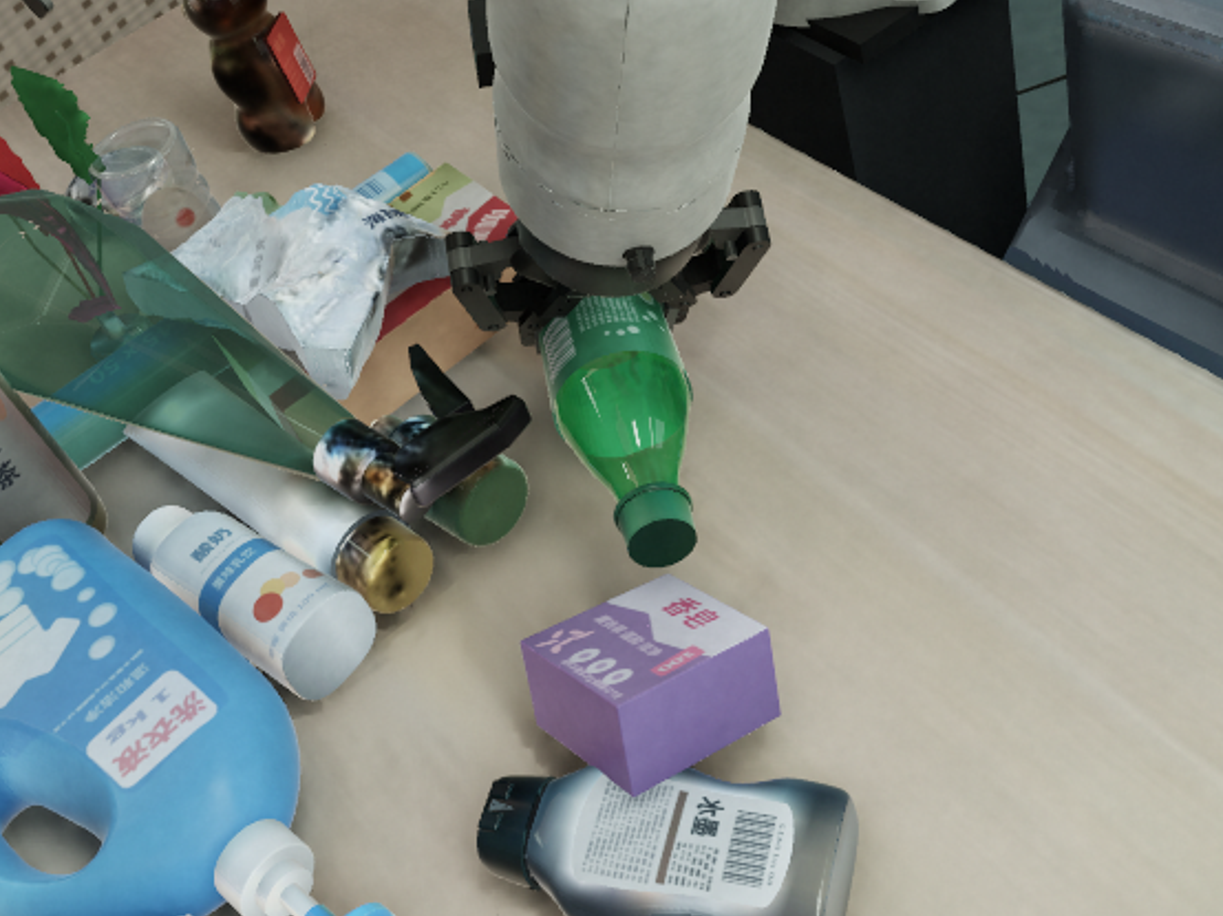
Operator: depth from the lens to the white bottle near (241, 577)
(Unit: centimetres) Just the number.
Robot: 63.3
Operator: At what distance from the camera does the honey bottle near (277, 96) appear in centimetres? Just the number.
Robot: 92.9
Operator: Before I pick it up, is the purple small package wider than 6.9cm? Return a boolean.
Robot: true
